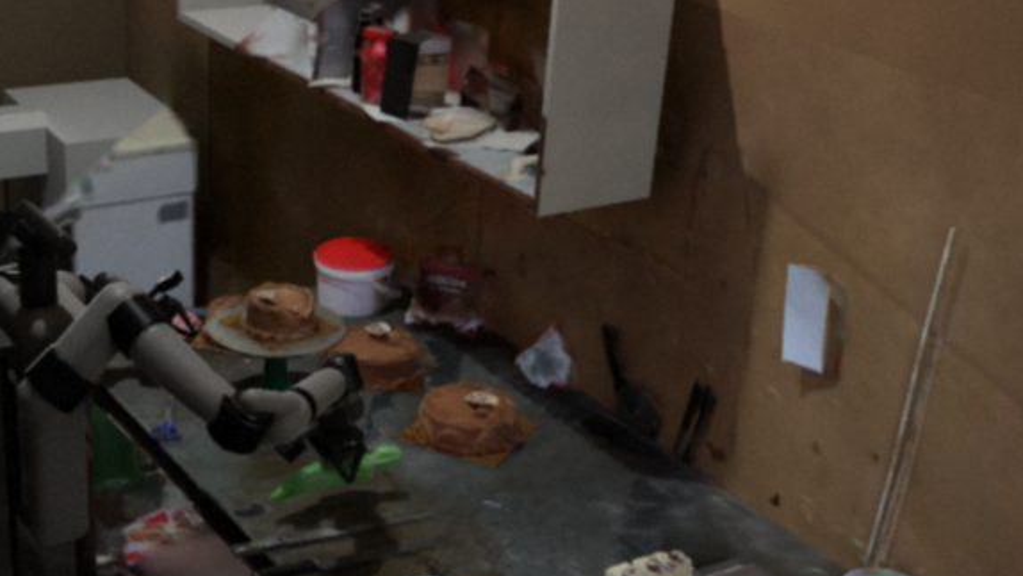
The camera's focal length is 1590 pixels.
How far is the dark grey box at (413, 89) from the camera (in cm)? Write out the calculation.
Real size ≈ 18.8 cm
Opposite edges: (410, 122), (421, 30)
Size in pixels = √((421 − 410)² + (122 − 30)²) = 93 px
Depth = focal length × real size ÷ size in pixels = 1590 × 18.8 ÷ 93 = 321.4 cm
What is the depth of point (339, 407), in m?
2.730
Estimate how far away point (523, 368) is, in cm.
329.9
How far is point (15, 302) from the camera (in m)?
2.562
